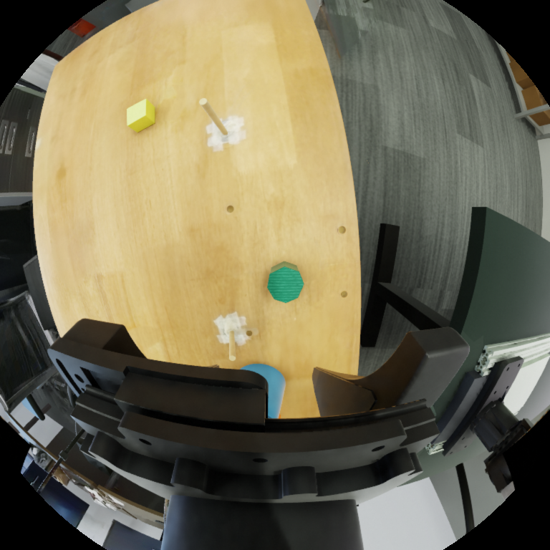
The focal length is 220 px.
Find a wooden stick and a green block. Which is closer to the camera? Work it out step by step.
Wooden stick: pixel (229, 329), depth ≈ 27.9 cm
Green block: pixel (283, 274), depth ≈ 22.9 cm
Compare the depths: 22.9 < 27.9
Closer to the camera: green block
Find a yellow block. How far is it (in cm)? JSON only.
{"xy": [145, 110], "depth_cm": 19.5}
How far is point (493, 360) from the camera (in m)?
0.180
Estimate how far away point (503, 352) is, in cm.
17.7
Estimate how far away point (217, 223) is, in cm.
25.4
